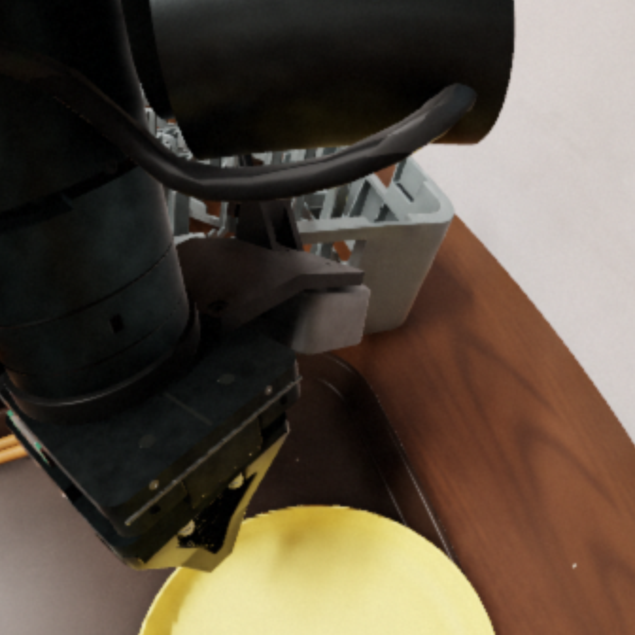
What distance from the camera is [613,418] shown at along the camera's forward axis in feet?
1.243

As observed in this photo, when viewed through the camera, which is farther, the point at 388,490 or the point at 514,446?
the point at 514,446

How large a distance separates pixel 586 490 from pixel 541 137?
0.946ft

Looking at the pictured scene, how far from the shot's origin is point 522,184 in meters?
0.426

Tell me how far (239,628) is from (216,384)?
159 millimetres

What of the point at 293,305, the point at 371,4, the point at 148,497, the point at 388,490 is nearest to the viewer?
the point at 371,4

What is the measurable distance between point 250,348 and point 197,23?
8.7 centimetres

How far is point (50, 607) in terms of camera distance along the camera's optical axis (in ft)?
0.645

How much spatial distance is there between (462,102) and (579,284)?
373mm

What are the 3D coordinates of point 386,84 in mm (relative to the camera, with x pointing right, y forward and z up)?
(12, 81, 40)

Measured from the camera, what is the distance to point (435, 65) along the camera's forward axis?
7.8 cm

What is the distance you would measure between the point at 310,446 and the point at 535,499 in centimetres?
16.1

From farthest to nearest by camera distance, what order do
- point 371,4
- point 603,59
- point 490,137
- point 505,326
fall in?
point 490,137, point 505,326, point 603,59, point 371,4

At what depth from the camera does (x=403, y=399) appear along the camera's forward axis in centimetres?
33.7

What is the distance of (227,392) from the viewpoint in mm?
123

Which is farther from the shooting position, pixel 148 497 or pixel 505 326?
pixel 505 326

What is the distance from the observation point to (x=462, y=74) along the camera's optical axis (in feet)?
0.261

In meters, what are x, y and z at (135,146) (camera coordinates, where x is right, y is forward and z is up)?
(-0.033, 0.088, 0.033)

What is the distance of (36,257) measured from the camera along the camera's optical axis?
92mm

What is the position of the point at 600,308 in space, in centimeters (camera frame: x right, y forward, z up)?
(23.5, 38.2, 1.6)

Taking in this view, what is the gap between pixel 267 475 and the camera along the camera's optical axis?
27.4 centimetres

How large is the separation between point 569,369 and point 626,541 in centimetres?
15.3

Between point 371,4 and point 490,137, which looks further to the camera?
point 490,137
